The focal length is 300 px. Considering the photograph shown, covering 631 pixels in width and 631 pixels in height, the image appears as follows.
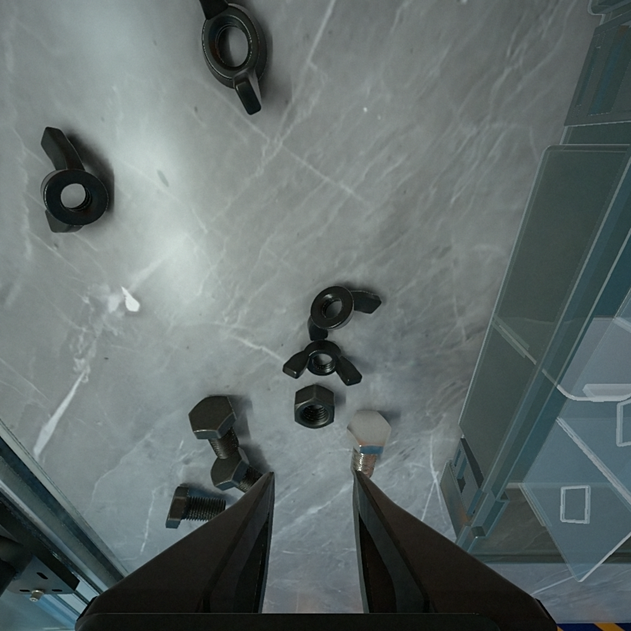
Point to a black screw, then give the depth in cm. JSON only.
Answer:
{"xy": [218, 429], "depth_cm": 16.5}

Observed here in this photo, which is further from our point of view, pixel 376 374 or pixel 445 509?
pixel 445 509

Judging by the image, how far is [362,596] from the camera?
0.325 feet

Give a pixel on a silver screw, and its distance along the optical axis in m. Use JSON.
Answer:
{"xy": [366, 447], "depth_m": 0.170}

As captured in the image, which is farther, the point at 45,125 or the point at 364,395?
the point at 364,395

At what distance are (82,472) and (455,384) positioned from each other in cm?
27.8

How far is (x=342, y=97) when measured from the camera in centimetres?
10.9

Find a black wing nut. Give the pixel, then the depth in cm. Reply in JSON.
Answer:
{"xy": [313, 348], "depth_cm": 15.9}

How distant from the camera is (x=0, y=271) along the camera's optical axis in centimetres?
14.6

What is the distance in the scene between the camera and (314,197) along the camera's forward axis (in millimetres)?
126

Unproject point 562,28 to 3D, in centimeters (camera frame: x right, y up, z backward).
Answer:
(8.2, 9.5, -9.9)

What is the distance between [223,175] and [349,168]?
52 millimetres

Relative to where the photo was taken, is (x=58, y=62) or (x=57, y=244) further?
(x=57, y=244)

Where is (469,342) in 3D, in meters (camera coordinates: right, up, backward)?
(0.084, -0.015, -0.162)

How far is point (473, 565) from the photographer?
61mm

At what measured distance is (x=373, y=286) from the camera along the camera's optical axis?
0.479ft

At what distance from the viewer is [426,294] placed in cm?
14.8

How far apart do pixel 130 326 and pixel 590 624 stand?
0.705 m

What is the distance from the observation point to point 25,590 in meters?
0.316

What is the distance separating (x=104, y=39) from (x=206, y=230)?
6.9 centimetres
